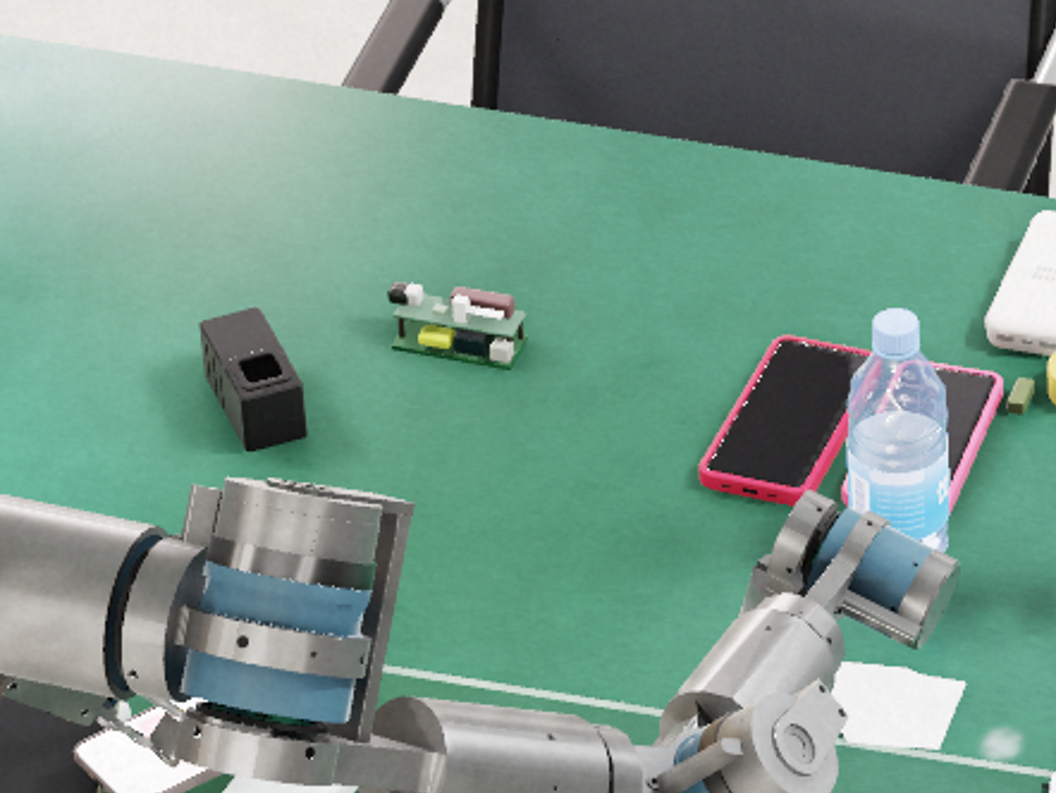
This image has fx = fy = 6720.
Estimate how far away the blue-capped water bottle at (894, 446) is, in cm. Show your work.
Real span: about 6.8 cm
Edge pixels: (848, 446), (948, 446)
Span in pixels = 948 - 848 = 100 px
Depth = focal length * real span / span in pixels = 6720 * 6.8 / 100 = 457.0 cm
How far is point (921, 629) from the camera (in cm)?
400.4
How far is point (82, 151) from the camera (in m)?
5.012
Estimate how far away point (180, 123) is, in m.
5.038
